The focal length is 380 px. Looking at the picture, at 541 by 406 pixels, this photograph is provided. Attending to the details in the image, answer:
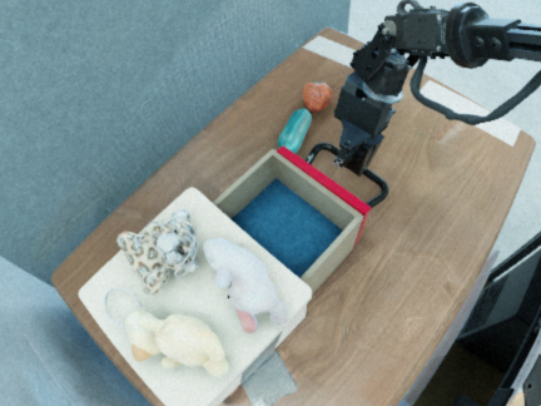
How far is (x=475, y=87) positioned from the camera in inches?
54.09

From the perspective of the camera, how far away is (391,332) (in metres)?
0.363

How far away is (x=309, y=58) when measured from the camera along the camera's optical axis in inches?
21.95

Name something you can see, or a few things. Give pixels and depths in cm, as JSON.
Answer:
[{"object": "strawberry", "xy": [317, 92], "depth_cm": 47.5}, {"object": "teal capsule", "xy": [293, 142], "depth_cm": 45.6}, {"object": "leopard plush toy", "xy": [160, 251], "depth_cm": 28.4}, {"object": "yellow toy", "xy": [182, 346], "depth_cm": 24.7}]

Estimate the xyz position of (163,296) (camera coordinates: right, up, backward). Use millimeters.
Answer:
(-88, -77, -297)

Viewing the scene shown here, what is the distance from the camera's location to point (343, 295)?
38.7 cm

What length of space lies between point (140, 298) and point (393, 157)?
340mm

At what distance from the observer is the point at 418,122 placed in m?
0.485

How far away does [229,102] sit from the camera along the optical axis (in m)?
0.534

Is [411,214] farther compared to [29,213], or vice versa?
[411,214]

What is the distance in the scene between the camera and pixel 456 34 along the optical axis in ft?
0.702

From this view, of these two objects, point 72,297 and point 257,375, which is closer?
point 257,375

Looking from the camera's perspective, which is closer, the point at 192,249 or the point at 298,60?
the point at 192,249

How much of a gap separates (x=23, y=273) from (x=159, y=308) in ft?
1.045

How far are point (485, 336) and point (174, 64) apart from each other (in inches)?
29.07

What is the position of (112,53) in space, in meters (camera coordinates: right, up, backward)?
(-0.157, 0.143, -0.328)

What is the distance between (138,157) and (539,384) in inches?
20.45

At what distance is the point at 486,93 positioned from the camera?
53.34 inches
